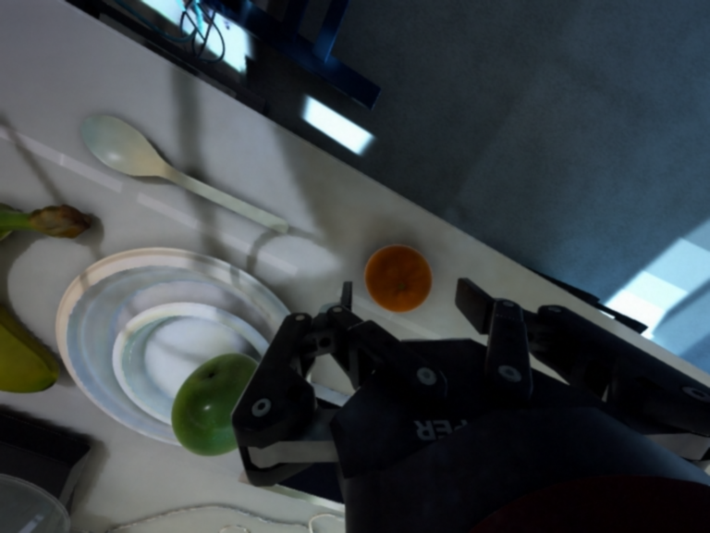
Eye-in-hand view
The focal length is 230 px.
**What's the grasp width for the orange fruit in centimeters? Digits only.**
5.0

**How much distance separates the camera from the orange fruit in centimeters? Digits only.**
15.8

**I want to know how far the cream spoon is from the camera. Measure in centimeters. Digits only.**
16.3

